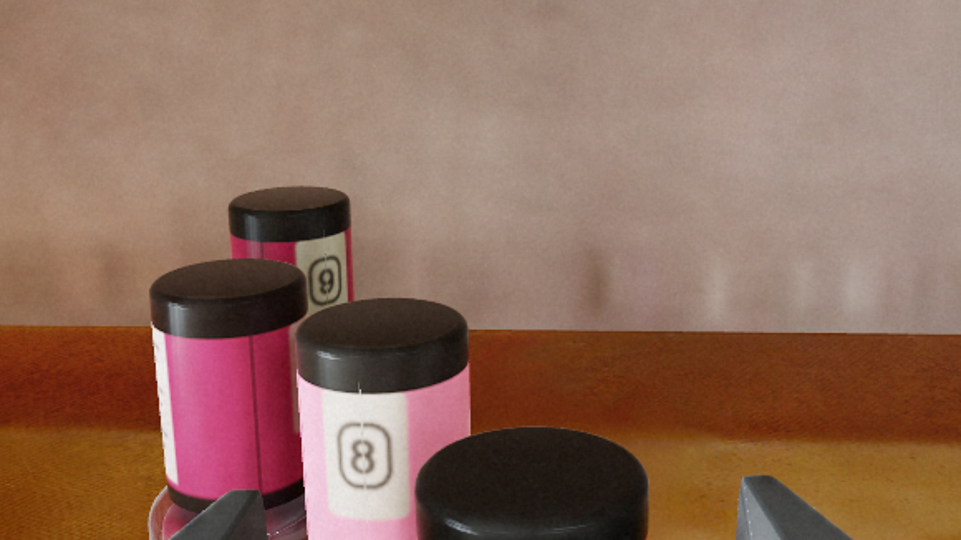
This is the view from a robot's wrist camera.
The fingertips would draw level with the spot at column 310, row 192 after a forward move of 0.117 m.
To bring the tool in line with the spot at column 310, row 192, nudge it left.
The Euclidean distance from the gripper fingertips to the spot at column 767, row 340 is 0.257 m.
